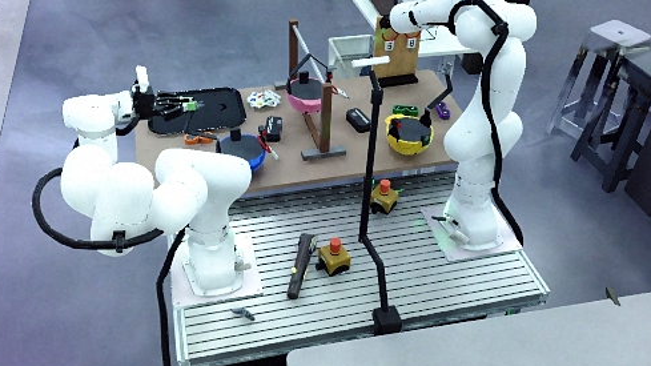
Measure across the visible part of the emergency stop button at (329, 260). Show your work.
True size: about 10.6 cm
Edge pixels: (315, 269), (345, 250)
Apparent size = sqrt((345 - 315)^2 + (269 - 250)^2) = 36 px
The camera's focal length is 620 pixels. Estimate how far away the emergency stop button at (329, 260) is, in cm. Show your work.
Depth = focal length * true size / apparent size = 620 * 10.6 / 36 = 182.6 cm
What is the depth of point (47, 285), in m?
2.769
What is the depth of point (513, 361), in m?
1.662
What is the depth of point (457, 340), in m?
1.709
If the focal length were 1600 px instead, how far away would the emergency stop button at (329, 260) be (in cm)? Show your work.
Depth = focal length * true size / apparent size = 1600 * 10.6 / 36 = 471.1 cm
